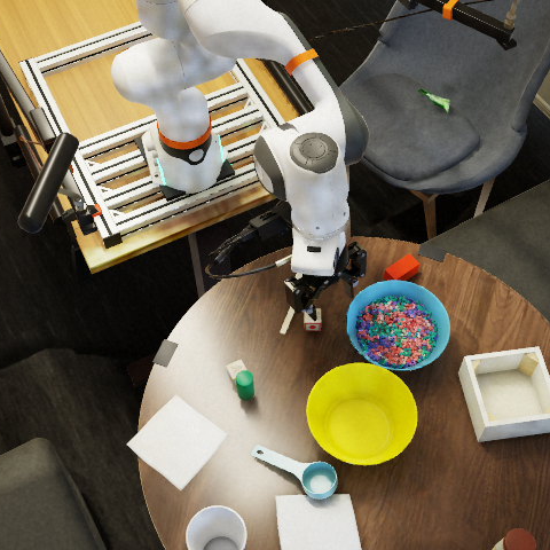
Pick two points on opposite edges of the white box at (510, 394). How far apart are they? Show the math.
Physical size ≈ 14.0 cm
Edges: (504, 350), (516, 436)
Apparent size = sqrt((516 - 504)^2 + (436 - 350)^2) = 87 px
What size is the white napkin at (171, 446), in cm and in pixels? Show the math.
Physical size ≈ 11.8 cm
Edges: (153, 468), (200, 414)
Apparent size = sqrt((200 - 153)^2 + (468 - 414)^2) = 72 px
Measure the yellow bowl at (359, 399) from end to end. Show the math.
Physical size ≈ 17.6 cm
Edges: (307, 414), (417, 414)
Apparent size = 417 - 307 = 110 px
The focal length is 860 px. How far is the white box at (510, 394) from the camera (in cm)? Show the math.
Depth = focal length * physical size / apparent size = 860 * 14.0 / 87 = 138.4 cm
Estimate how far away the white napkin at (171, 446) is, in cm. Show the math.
Depth = focal length * physical size / apparent size = 860 * 11.8 / 72 = 140.9 cm
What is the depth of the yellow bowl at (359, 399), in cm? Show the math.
Depth = focal length * physical size / apparent size = 860 * 17.6 / 110 = 137.6 cm
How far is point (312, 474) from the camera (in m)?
1.385
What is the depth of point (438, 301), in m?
1.483
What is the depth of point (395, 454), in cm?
133.3
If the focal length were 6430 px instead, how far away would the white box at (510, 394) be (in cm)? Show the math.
Depth = focal length * physical size / apparent size = 6430 * 14.0 / 87 = 1034.7 cm
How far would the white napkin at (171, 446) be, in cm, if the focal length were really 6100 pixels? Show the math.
Depth = focal length * physical size / apparent size = 6100 * 11.8 / 72 = 999.7 cm
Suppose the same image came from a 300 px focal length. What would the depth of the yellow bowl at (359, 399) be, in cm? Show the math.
Depth = focal length * physical size / apparent size = 300 * 17.6 / 110 = 48.0 cm
